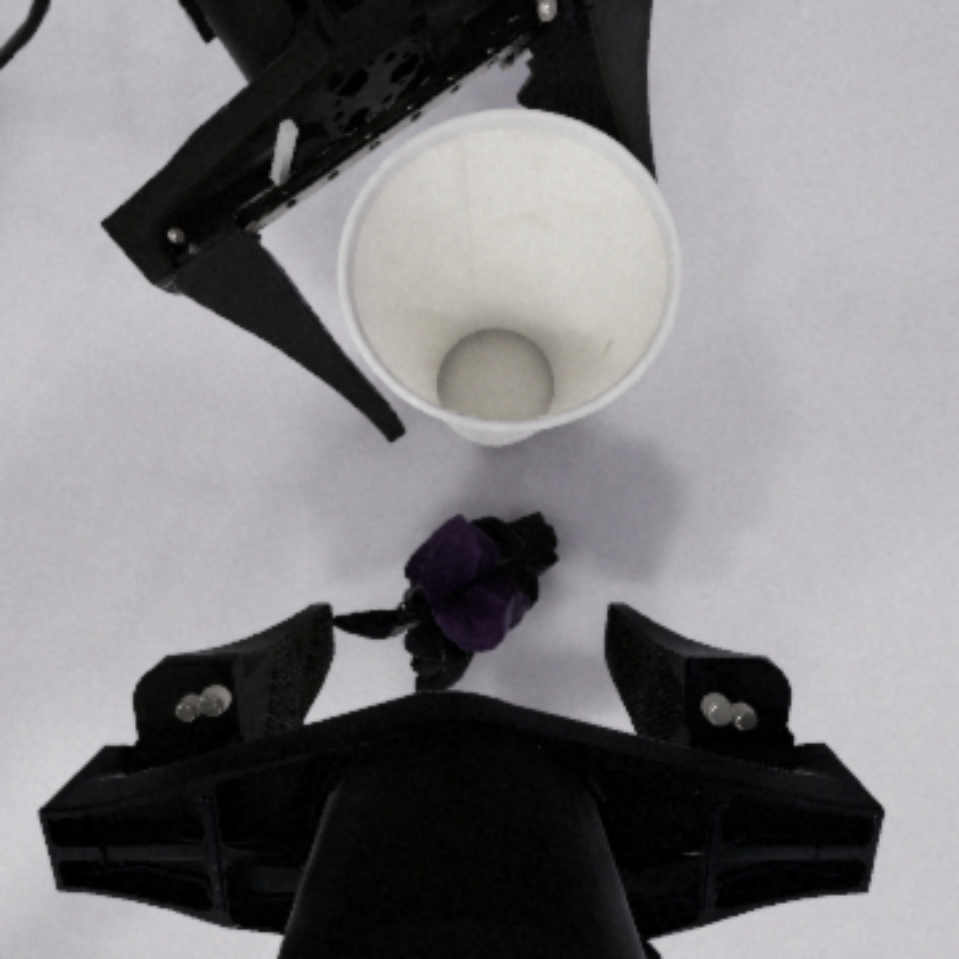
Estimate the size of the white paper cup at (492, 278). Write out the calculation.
Actual size ≈ 8.7 cm
Endpoints: (357, 346), (662, 194)
Apparent size = √((662 - 357)² + (346 - 194)²) = 341 px
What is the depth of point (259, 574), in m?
0.24
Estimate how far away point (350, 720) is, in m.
0.10
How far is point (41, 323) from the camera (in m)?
0.25
